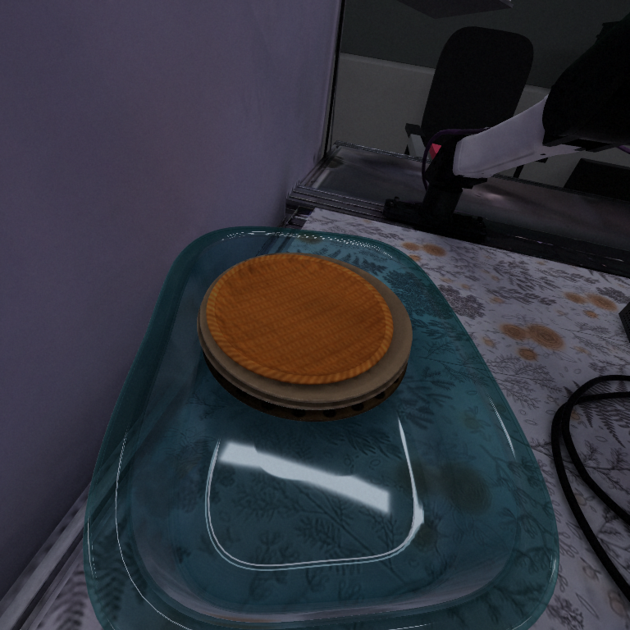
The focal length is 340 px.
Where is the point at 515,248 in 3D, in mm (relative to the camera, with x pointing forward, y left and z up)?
(625, -373, 123)

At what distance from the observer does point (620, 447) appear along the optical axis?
1.046 feet

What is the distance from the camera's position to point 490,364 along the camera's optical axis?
15.03 inches

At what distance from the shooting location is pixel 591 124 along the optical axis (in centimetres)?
30.9

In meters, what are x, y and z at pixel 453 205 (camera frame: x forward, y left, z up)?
(0.621, -0.255, 0.202)

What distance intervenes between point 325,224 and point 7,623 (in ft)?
1.852

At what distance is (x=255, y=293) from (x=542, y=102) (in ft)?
1.226

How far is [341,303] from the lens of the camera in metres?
0.348

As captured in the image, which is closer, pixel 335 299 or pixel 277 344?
pixel 277 344

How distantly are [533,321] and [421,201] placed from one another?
0.405m

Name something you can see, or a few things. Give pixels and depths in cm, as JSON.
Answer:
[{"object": "beige dish", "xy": [400, 338], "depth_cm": 31.4}, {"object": "orange disc", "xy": [349, 323], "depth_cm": 32.7}, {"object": "outer black ethernet cable", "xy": [614, 576], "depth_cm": 23.2}, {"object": "inner black ethernet cable", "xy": [579, 469], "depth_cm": 28.9}]

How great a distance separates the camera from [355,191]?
0.750 metres

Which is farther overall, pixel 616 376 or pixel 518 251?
pixel 518 251

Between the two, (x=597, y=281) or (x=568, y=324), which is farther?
(x=597, y=281)

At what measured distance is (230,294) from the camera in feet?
1.068

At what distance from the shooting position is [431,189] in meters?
0.617

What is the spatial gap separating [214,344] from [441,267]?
399 mm

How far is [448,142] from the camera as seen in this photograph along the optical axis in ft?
1.829
